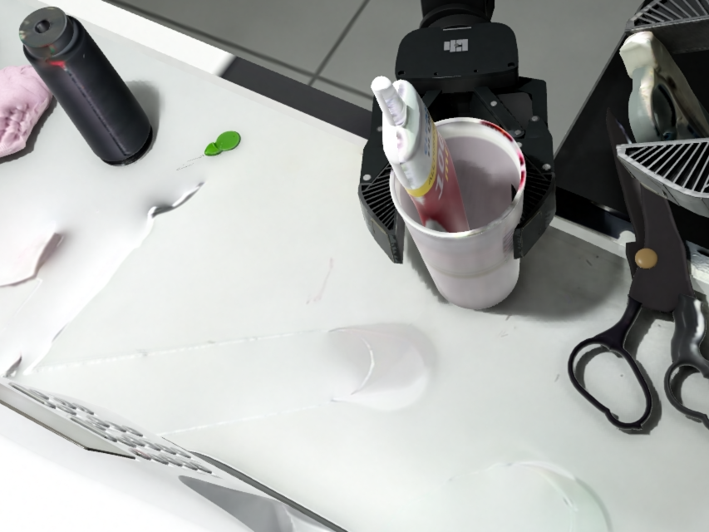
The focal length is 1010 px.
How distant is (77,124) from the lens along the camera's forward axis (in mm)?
686

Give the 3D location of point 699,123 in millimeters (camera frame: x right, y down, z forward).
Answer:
(150, -62, 439)

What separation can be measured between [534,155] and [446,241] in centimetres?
9.3

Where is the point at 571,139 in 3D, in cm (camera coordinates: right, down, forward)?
(27.6, -16.1, 128.5)

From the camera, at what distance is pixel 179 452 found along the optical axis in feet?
1.579

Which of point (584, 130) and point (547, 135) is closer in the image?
point (547, 135)

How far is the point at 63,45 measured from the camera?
62.4cm

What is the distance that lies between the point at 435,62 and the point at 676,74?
0.723ft

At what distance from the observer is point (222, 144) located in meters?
0.719

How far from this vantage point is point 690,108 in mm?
433

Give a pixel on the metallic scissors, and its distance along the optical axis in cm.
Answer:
(656, 71), 41.3 cm

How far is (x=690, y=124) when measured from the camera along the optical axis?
0.433 meters

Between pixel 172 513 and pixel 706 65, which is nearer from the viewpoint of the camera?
pixel 172 513

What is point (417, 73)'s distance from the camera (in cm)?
62.1

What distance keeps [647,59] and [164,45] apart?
1.437 feet

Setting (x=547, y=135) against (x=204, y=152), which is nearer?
(x=547, y=135)

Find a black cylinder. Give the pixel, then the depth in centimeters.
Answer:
(45, 40), 61.9 centimeters

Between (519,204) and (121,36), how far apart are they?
0.381m

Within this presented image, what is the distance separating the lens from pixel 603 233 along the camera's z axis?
619 mm
